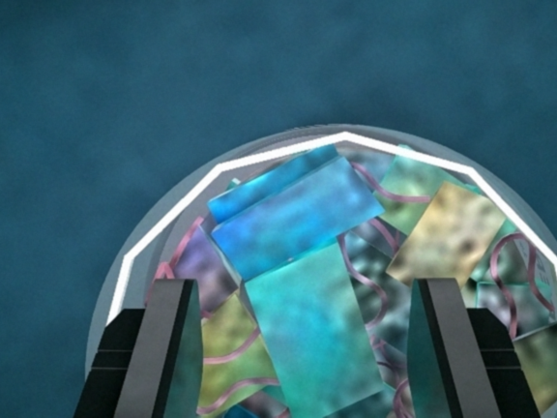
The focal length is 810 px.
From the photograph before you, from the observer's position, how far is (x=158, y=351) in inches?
4.70

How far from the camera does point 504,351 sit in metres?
0.125

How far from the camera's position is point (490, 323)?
0.130 m

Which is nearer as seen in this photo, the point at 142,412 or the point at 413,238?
the point at 142,412

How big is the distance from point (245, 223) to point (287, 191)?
1.0cm

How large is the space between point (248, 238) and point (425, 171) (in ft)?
0.141

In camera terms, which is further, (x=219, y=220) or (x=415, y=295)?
(x=219, y=220)

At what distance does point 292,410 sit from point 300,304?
0.021 meters

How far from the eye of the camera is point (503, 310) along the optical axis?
0.176m

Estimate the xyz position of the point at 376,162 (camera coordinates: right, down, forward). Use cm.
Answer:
(2.1, -1.0, 17.6)

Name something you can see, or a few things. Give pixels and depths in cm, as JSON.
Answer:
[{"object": "turquoise block", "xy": [311, 356], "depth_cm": 15.8}]

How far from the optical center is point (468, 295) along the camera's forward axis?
17.7 centimetres

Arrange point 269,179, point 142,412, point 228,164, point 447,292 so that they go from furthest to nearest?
1. point 269,179
2. point 228,164
3. point 447,292
4. point 142,412

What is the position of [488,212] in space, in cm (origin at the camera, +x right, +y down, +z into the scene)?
(4.1, 0.1, 15.5)

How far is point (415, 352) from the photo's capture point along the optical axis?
13.7cm

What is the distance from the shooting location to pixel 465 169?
151 millimetres

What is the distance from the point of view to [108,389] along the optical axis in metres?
0.118

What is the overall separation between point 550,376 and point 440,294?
0.051 m
